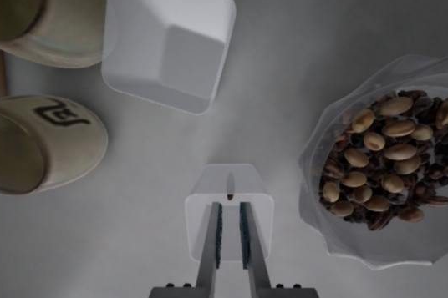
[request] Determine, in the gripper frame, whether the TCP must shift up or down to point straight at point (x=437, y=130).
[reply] up
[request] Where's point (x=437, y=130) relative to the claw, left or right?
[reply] right
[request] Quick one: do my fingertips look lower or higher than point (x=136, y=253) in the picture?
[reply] higher
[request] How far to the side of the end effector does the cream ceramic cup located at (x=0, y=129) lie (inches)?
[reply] 7.5 inches to the left
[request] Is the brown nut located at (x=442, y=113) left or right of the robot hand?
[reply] right
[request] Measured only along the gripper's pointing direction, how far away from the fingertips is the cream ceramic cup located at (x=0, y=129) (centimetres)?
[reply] about 0.9 centimetres
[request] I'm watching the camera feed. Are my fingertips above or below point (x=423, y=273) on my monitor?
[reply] above
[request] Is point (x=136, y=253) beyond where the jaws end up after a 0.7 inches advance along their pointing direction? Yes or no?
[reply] yes
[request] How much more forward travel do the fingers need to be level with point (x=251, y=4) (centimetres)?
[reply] about 4.1 centimetres
